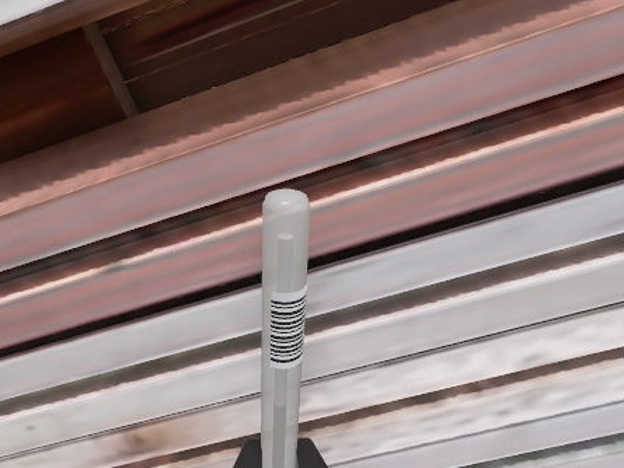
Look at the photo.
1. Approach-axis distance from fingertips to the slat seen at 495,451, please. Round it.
2 centimeters
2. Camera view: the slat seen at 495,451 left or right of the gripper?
right
